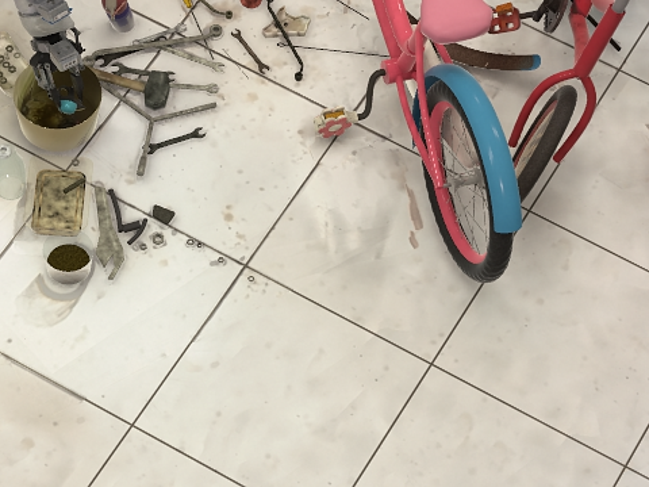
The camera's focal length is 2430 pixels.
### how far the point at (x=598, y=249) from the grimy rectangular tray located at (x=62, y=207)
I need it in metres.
My estimate is 0.99 m.

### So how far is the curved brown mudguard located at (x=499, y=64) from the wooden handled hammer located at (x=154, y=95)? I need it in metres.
Around 0.67 m.

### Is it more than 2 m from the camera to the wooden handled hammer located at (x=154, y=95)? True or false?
true

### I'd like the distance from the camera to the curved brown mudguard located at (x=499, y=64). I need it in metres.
Approximately 4.67 m.

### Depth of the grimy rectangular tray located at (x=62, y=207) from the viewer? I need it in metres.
Approximately 4.45 m.

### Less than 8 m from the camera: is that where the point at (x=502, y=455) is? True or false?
true

